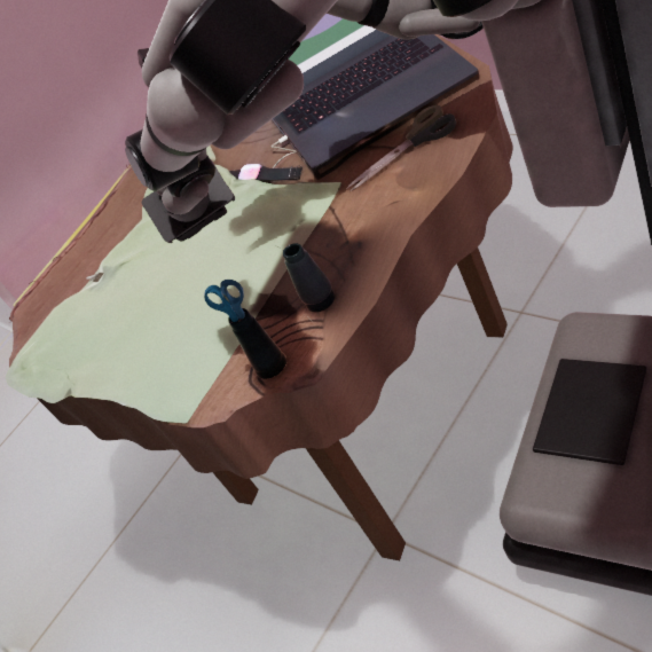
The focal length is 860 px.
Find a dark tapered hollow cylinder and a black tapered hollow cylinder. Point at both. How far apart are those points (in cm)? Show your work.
Dark tapered hollow cylinder: at (307, 291), depth ≈ 118.5 cm
Black tapered hollow cylinder: at (246, 336), depth ≈ 111.7 cm
Gap across the image ≈ 9.9 cm
Depth gap = 118.5 - 111.7 = 6.8 cm
Distance = √(gap across the image² + depth gap²) = √(9.9² + 6.8²) = 12.0 cm
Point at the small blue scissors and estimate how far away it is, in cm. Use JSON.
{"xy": [229, 309], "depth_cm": 110.2}
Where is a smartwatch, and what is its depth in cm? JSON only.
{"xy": [275, 174], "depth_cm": 148.6}
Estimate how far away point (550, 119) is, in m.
0.943
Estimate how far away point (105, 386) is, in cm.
129.4
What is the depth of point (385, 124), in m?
1.427
